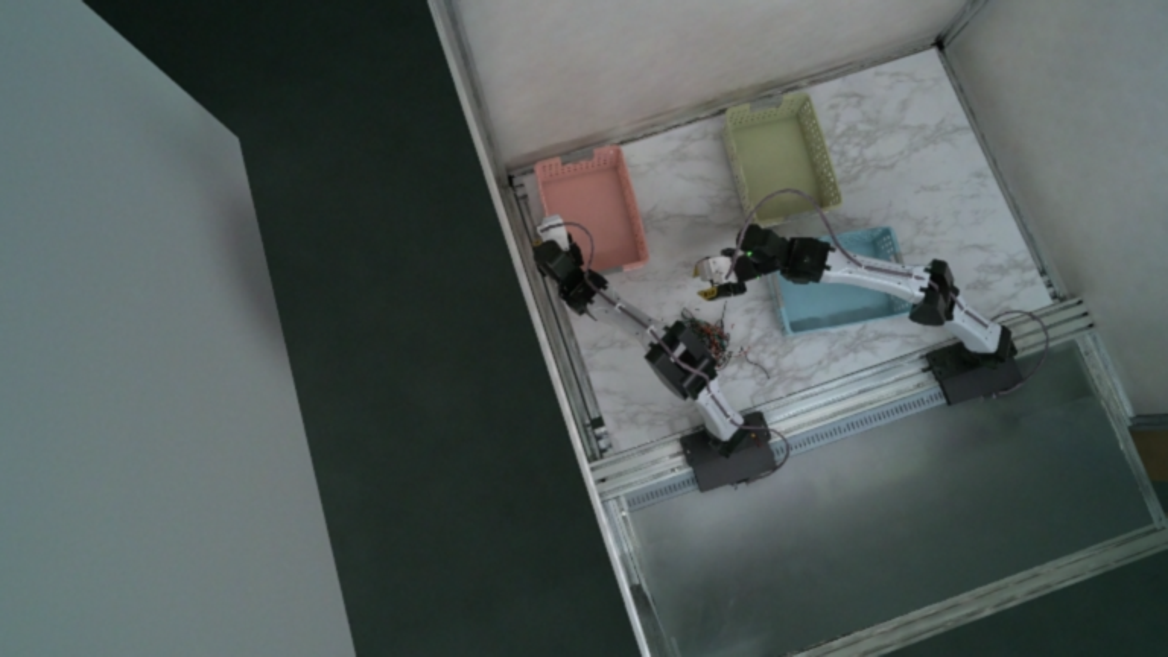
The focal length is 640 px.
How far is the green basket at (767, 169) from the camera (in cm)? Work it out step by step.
Physical size ~ 22.2 cm
Edge pixels: (733, 173), (827, 146)
Size in the image = sqrt((827 - 733)**2 + (173 - 146)**2) = 98 px
Distance = focal length * physical size / size in the image = 640 * 22.2 / 98 = 145.0 cm
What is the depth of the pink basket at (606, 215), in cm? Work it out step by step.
Physical size ~ 30.3 cm
Edge pixels: (576, 152), (607, 275)
Size in the image = sqrt((607 - 576)**2 + (275 - 152)**2) = 127 px
Distance = focal length * physical size / size in the image = 640 * 30.3 / 127 = 152.7 cm
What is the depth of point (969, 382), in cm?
147.8
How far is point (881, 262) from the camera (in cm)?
119.6
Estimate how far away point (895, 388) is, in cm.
149.2
